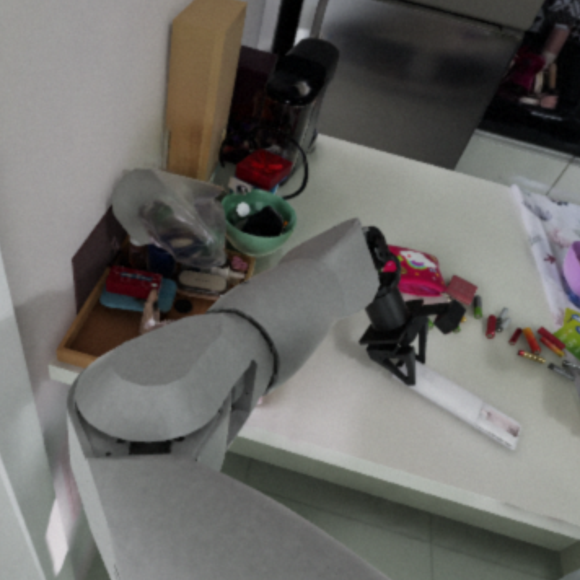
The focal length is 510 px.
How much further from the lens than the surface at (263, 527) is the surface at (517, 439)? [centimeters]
Roughly 49.9 centimeters.

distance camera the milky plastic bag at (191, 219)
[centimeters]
71.9 centimeters or so.

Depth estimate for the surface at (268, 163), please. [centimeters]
Maybe 95.8 centimeters.

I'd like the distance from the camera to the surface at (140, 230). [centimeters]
71.5 centimeters, roughly.

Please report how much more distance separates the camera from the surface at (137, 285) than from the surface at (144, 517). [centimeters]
Estimated 46.5 centimeters.

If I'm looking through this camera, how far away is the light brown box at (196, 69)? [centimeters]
Close to 79.7 centimeters.

